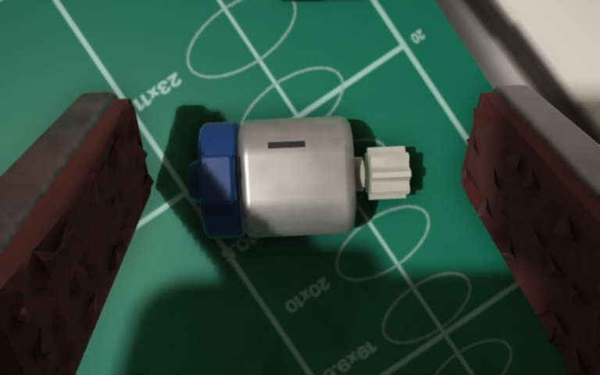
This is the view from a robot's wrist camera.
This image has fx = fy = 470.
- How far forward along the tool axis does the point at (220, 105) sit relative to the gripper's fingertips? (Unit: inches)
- About 0.7 inches
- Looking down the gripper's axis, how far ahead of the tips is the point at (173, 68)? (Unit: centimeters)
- About 2.2 centimeters
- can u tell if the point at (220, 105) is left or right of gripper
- Left
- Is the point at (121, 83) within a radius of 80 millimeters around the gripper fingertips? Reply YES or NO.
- YES
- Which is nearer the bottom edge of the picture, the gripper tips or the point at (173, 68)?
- The gripper tips
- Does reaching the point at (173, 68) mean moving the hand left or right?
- Left
